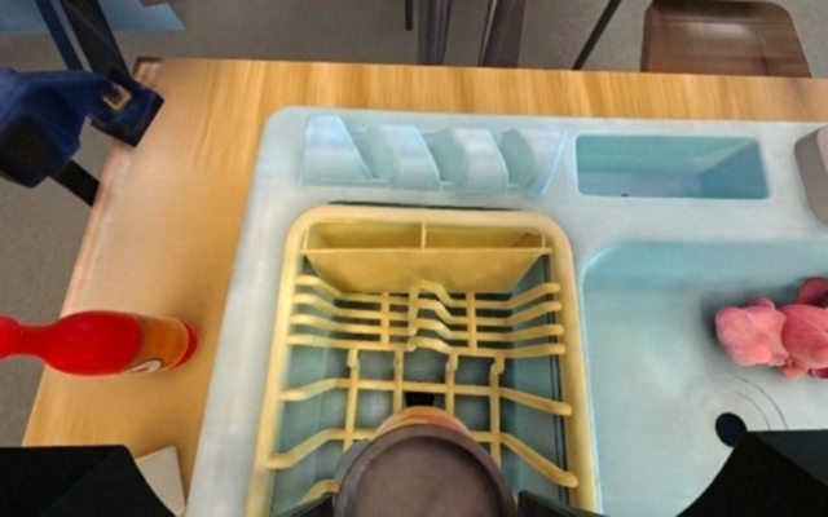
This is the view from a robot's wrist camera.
Looking at the image, does the yellow dish rack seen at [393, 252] sit to the right of the end effector?
No
In which direction and by how much should the end effector translate sideways to align with the pink stuffed toy seen at [767, 330] (millimeters)? Tell me briefly.
Approximately 186 millimetres to the right.
What's the distance between the gripper's fingertips and the surface at [677, 140] (millimeters)? Tell me briefly.
Close to 214 millimetres.
To center the gripper on the blue clamp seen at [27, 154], go left or right? Tell me briefly.
From what I can see, left.
